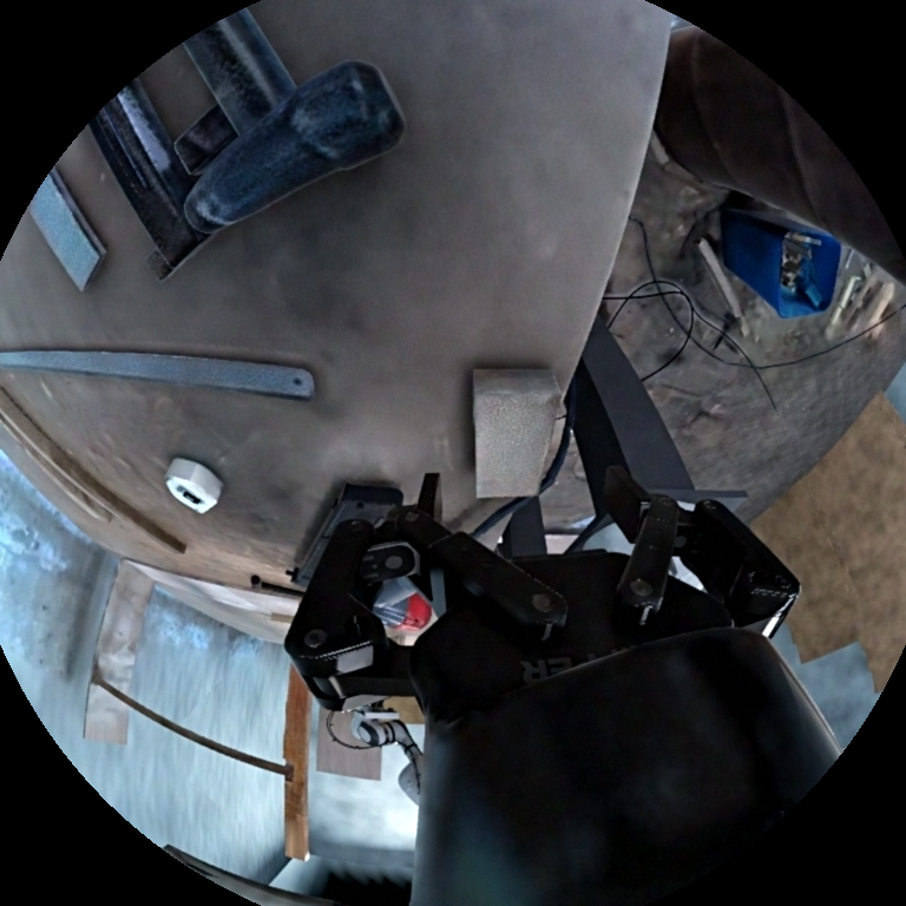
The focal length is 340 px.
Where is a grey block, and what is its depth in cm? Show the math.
Position in the image: (518, 412)
Opposite edges: (474, 433), (553, 431)
Size in the image = √((553 − 474)² + (433 − 431)²) = 79 px
Actual size ≈ 5.4 cm
Depth = focal length × actual size / size in the image = 340 × 5.4 / 79 = 23.2 cm
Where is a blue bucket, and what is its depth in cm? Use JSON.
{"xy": [763, 248], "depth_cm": 57.4}
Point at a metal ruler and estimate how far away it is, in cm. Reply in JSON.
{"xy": [174, 371], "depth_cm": 20.2}
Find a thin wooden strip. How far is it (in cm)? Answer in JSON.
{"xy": [124, 516], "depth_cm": 38.1}
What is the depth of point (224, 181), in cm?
8.3
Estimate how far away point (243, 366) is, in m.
0.207
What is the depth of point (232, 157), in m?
0.077
